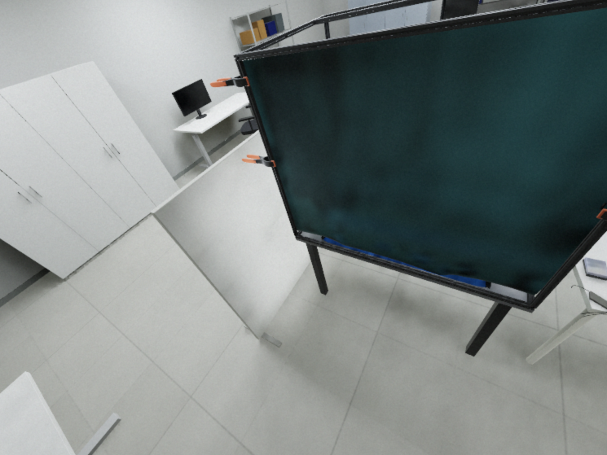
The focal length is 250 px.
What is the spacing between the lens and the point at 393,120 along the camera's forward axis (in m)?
0.82

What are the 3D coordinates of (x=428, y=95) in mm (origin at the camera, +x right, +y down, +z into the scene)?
(367, -388, 722)

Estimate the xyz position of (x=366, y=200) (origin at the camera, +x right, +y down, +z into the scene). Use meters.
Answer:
(0.287, -0.123, 1.123)

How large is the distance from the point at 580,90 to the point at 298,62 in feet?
2.48

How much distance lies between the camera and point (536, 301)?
0.99 metres

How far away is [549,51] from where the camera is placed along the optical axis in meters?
0.55

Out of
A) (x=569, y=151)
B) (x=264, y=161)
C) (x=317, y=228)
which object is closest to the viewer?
(x=569, y=151)

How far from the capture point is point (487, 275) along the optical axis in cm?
106.7

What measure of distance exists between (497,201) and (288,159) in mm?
850

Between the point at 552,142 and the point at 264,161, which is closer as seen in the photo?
the point at 552,142

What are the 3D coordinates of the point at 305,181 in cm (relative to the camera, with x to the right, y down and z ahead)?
(1.0, -23.5, 124.0)

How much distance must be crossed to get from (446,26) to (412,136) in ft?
0.97

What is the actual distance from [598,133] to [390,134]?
49.6 cm

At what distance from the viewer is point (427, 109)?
0.75m

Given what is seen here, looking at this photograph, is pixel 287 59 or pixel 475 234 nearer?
pixel 287 59

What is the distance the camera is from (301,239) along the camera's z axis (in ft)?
5.24

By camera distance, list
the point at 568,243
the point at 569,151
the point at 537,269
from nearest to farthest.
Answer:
1. the point at 569,151
2. the point at 568,243
3. the point at 537,269

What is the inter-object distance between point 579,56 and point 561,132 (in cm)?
17.2

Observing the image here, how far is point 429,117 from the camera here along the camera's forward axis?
2.493ft

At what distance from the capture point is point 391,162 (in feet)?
3.05

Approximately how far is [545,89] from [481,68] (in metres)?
0.15

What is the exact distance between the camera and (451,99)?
0.70 m

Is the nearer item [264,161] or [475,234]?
[475,234]
